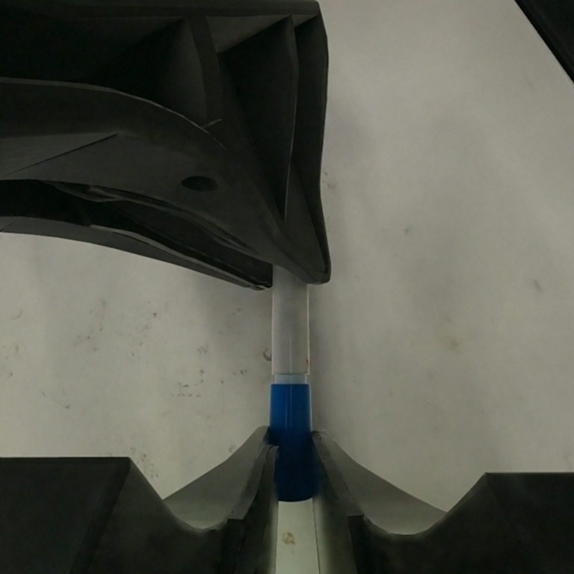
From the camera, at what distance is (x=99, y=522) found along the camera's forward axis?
0.77 inches

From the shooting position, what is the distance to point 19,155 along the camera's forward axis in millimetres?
37

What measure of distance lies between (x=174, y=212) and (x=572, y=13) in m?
0.221

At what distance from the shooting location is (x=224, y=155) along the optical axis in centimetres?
6.0

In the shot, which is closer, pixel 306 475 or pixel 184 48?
pixel 184 48

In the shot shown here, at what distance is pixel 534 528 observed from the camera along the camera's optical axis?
2.0 centimetres

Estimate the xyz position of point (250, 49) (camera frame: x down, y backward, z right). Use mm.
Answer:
(-54, -86, -8)

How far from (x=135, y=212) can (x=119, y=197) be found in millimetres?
29

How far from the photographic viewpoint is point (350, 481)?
0.254 feet

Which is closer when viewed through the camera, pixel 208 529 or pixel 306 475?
pixel 208 529

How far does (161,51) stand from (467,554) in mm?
63

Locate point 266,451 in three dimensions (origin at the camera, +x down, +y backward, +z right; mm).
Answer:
(42, -98, -5)

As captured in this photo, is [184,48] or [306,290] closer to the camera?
[184,48]

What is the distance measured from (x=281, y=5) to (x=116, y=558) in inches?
3.50

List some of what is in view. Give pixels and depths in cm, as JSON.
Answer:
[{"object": "blue pen cap", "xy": [294, 399], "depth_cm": 12.4}, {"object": "white pen", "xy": [293, 370], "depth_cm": 12.7}]

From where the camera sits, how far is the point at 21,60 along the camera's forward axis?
0.129 ft

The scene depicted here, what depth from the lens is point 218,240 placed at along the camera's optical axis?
0.089 m

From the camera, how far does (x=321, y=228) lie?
0.130 metres
